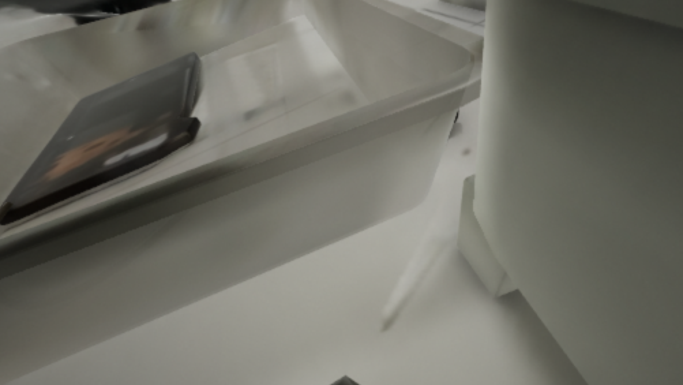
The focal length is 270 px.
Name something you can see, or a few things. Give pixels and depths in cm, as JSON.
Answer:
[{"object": "flat black panel", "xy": [93, 138], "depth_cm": 23.1}]

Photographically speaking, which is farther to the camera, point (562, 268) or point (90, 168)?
point (90, 168)

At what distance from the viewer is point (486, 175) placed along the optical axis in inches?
2.08

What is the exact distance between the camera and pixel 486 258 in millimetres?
81

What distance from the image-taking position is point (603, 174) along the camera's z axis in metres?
0.026

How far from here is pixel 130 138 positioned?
0.212 m

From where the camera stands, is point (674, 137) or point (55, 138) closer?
point (674, 137)

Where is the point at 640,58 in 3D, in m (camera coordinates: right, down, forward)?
(0.022, -0.010, 0.020)

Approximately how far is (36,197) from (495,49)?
276mm

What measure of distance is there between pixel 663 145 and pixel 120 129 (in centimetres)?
30.0

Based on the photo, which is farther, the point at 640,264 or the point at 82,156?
the point at 82,156

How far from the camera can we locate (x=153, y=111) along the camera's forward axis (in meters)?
0.237

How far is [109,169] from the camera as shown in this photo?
7.39 inches

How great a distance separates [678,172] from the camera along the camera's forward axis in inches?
0.80

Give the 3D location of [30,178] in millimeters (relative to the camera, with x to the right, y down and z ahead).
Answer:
(-240, -11, 211)

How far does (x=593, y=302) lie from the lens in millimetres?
35

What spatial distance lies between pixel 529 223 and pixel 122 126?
294mm
